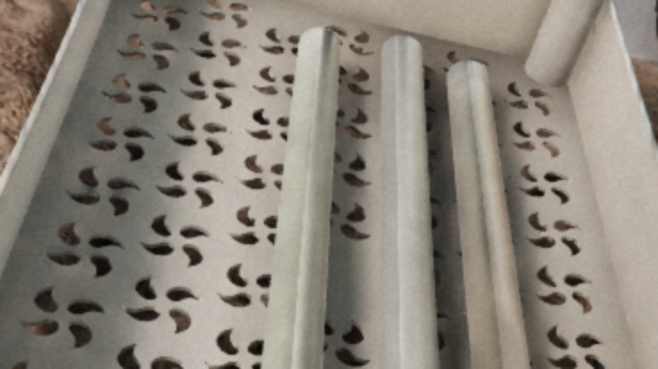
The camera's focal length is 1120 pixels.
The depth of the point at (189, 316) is 305 millimeters.
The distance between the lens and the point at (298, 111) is 370 millimeters.
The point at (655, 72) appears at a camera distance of 524 millimeters.
